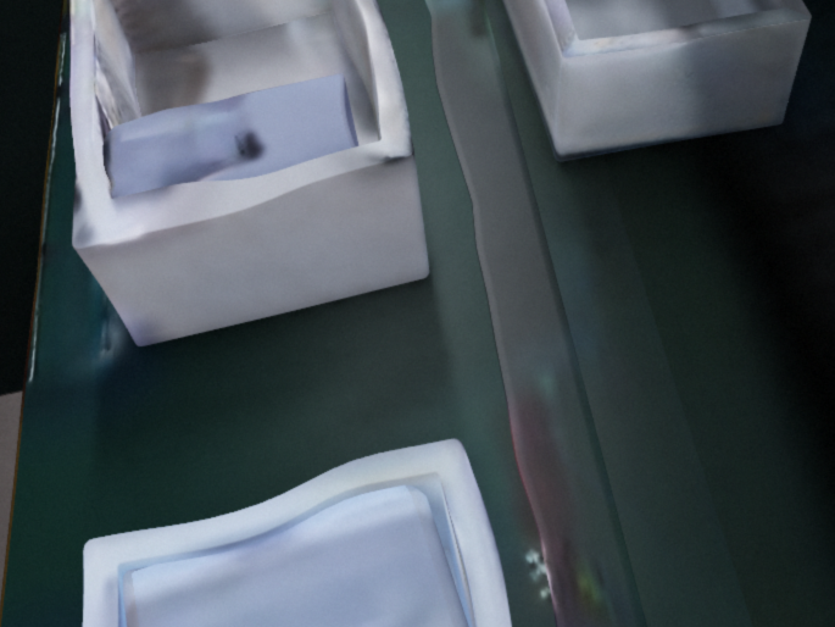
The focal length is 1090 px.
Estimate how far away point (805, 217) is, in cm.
76.2
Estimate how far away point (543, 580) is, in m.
0.609
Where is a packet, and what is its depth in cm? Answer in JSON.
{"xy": [310, 626], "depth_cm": 49.6}
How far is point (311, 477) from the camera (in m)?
0.653
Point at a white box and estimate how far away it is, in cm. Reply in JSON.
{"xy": [256, 1], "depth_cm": 84.8}
